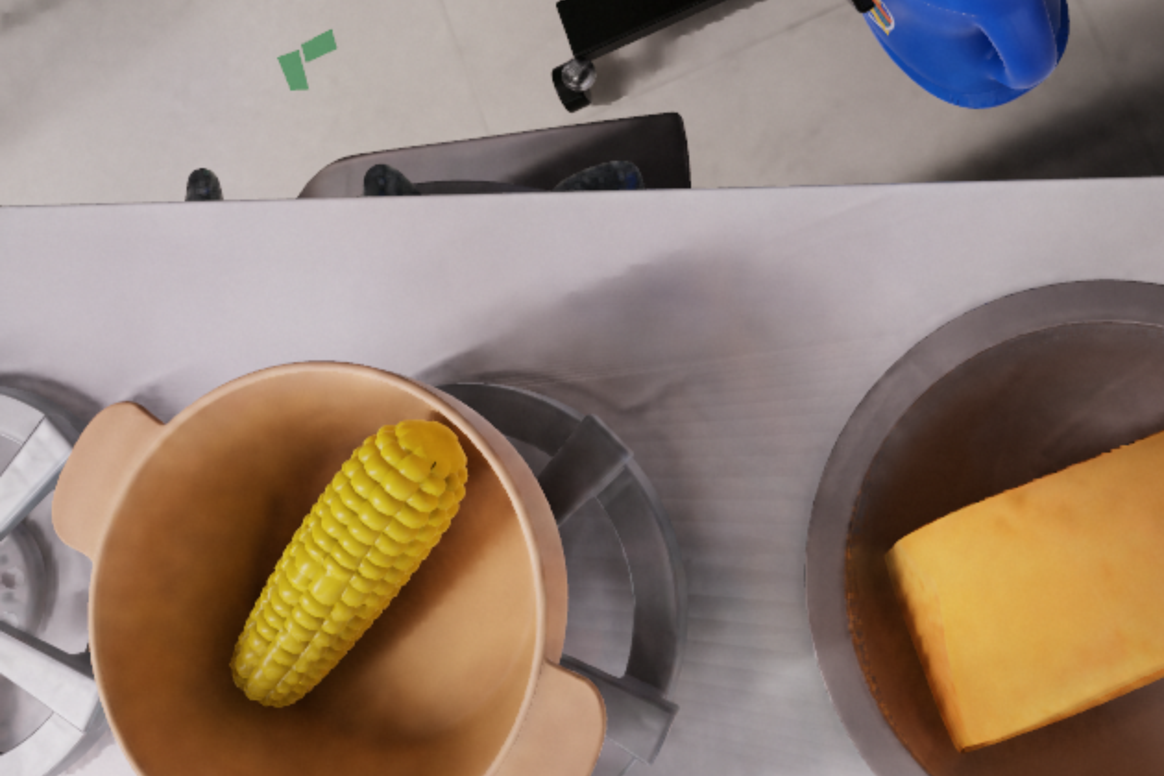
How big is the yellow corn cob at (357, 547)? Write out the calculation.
Real size ≈ 8.7 cm
Edges: (248, 698), (445, 426)
Size in the image = √((445 − 248)² + (698 − 426)²) = 336 px
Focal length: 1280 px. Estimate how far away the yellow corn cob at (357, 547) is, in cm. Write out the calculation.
Depth = focal length × real size ÷ size in the image = 1280 × 8.7 ÷ 336 = 33.1 cm
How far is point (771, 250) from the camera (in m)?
0.377
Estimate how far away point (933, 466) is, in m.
0.395
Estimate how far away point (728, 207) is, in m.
0.381
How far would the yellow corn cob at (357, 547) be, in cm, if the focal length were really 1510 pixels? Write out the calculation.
Depth = focal length × real size ÷ size in the image = 1510 × 8.7 ÷ 336 = 39.1 cm
